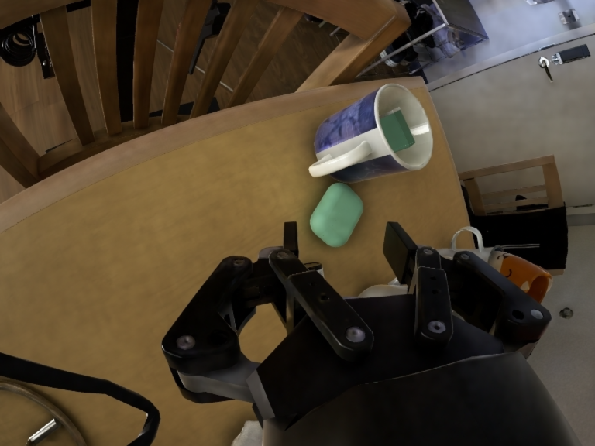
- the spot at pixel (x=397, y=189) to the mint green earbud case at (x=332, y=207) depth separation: 3.2 inches
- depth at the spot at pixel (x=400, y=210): 13.6 inches
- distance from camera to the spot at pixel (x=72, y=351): 6.3 inches
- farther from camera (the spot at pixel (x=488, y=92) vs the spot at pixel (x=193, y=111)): the spot at pixel (x=488, y=92)
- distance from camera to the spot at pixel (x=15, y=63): 8.9 inches
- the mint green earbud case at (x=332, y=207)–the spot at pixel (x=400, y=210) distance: 5.0 inches
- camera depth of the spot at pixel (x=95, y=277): 6.9 inches
